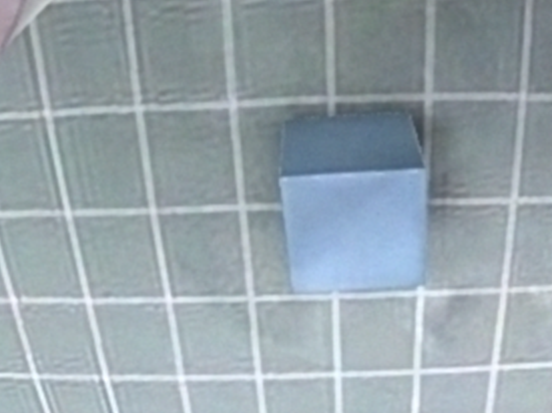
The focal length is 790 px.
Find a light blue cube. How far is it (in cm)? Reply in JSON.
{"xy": [350, 199], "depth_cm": 27.7}
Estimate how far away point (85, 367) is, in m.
0.38
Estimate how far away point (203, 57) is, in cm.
30.4
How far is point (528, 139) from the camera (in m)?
0.32
